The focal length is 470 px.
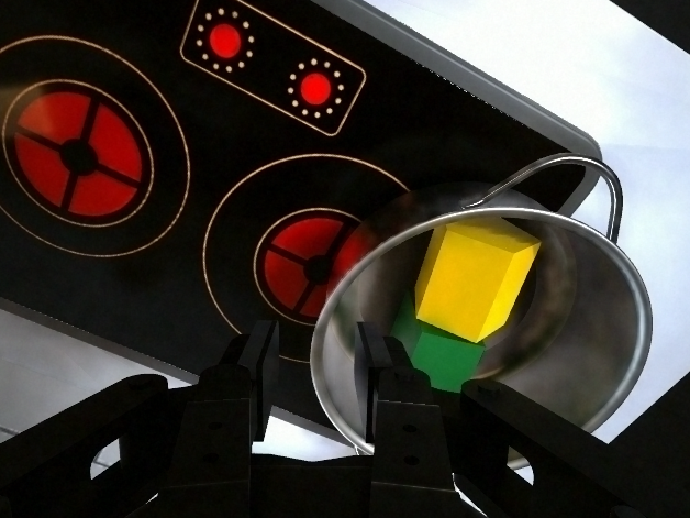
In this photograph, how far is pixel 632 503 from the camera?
7.5 cm

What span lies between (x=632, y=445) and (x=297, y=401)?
3.596 feet

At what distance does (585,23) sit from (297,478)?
7.21 inches

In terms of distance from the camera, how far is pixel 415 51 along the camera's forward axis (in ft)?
0.571

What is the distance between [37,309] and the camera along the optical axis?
0.220 m

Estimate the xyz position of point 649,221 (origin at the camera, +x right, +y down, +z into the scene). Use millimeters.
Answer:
(133, -16, 212)

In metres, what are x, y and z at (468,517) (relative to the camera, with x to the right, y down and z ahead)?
(0.019, 0.039, 0.072)

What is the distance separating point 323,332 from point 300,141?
77 mm

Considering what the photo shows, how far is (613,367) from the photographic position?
0.611 ft

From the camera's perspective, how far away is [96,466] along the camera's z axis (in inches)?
8.59

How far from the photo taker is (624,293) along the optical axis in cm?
16.9

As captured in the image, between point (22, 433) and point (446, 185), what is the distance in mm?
154

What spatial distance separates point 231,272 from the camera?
0.701ft

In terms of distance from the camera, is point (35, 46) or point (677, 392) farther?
point (677, 392)

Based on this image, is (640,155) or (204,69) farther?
(640,155)

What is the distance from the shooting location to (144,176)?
192mm

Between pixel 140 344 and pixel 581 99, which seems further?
pixel 140 344
